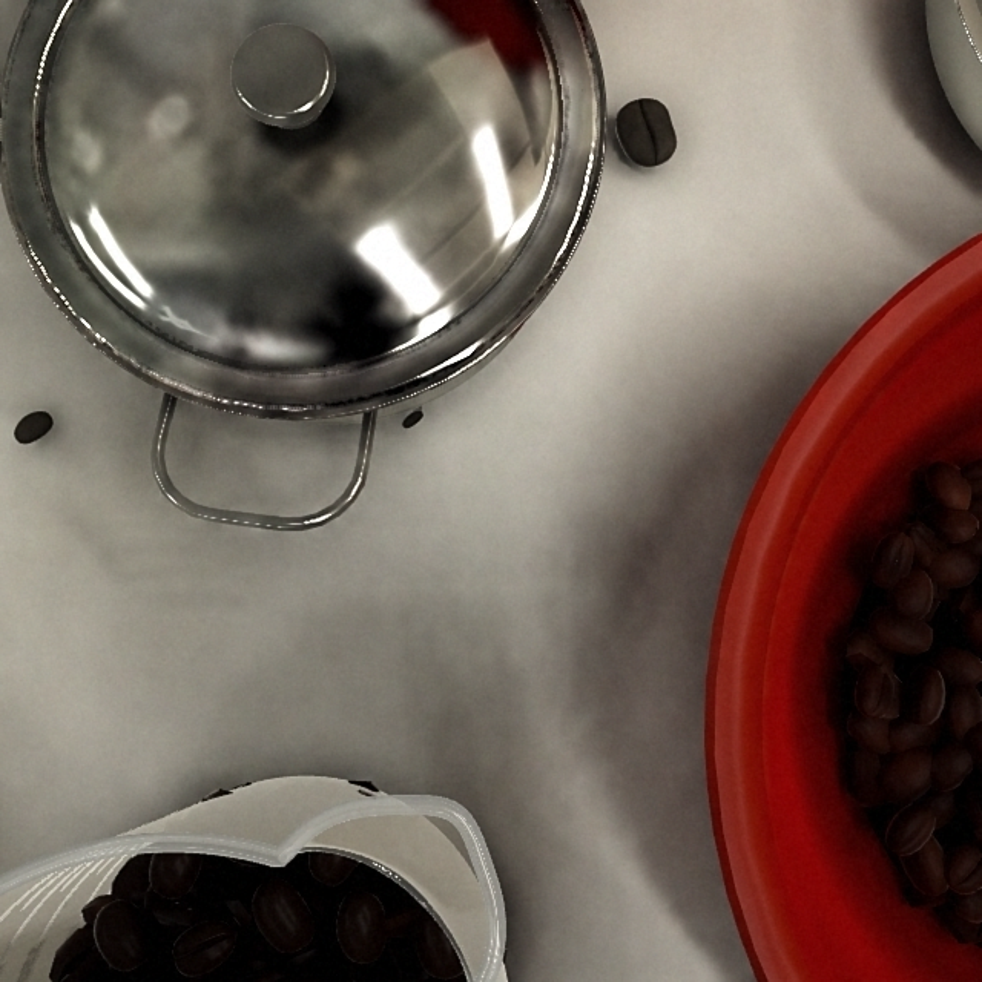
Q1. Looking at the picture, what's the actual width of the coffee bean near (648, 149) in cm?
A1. 1.0 centimeters

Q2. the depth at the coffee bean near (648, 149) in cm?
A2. 20.5 centimeters

